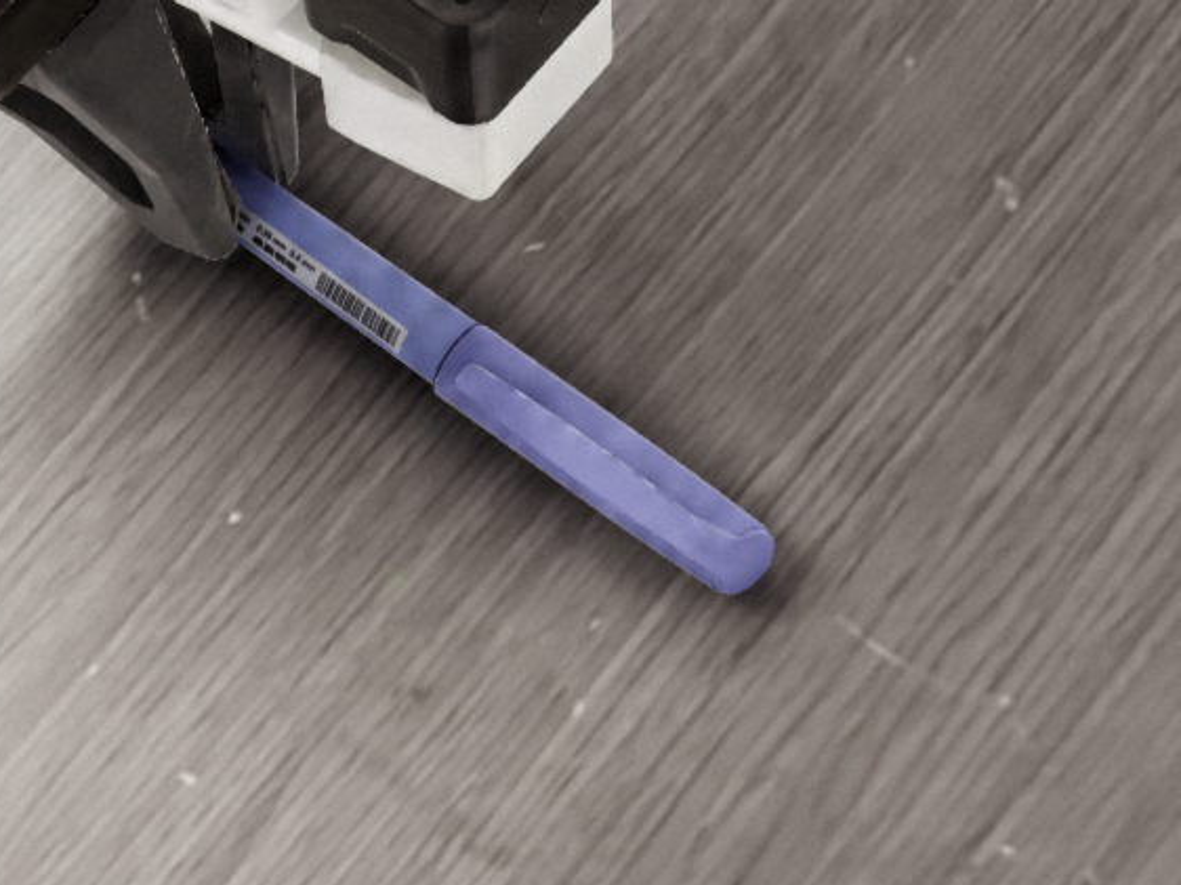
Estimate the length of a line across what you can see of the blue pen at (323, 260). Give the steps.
Actual size ~ 1.1 cm
Endpoints: (302, 289), (345, 231)
Size in the image = sqrt((345 - 302)**2 + (289 - 231)**2) = 72 px
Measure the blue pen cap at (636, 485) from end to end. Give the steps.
Actual size ~ 6.0 cm
Endpoints: (447, 350), (762, 575)
Size in the image = sqrt((762 - 447)**2 + (575 - 350)**2) = 387 px
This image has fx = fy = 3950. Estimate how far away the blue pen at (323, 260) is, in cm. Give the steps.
Distance = focal length * actual size / size in the image = 3950 * 1.1 / 72 = 60.3 cm
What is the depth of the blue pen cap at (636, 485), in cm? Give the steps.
Distance = focal length * actual size / size in the image = 3950 * 6.0 / 387 = 61.2 cm
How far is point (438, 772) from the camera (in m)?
0.600
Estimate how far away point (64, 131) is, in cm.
61.3
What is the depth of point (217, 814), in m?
0.599
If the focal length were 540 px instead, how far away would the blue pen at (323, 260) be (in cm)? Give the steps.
Distance = focal length * actual size / size in the image = 540 * 1.1 / 72 = 8.2 cm
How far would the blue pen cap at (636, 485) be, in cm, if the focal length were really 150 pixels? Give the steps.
Distance = focal length * actual size / size in the image = 150 * 6.0 / 387 = 2.3 cm
